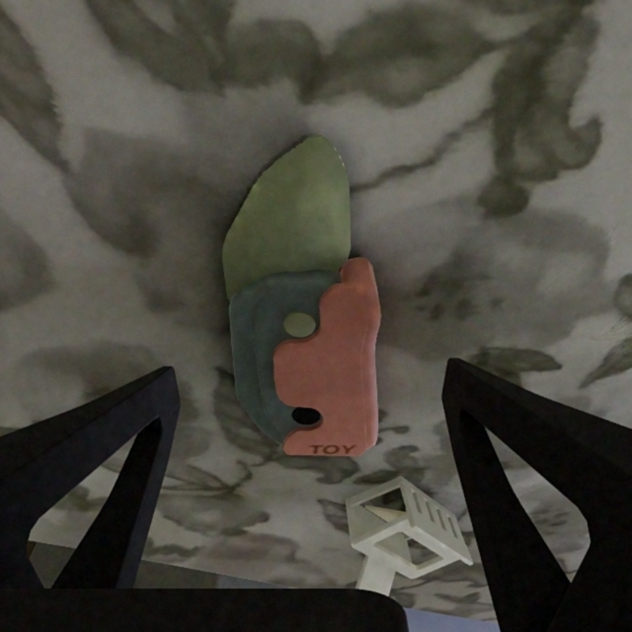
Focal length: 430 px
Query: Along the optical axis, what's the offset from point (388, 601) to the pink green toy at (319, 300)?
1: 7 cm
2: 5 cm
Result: 1
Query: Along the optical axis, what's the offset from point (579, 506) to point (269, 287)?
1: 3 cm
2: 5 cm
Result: 2
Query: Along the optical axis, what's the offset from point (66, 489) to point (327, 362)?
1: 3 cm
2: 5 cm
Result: 2
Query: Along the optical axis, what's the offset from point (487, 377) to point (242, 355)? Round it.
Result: 3 cm
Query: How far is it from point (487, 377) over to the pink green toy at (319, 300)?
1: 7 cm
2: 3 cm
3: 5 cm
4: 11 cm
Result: 3
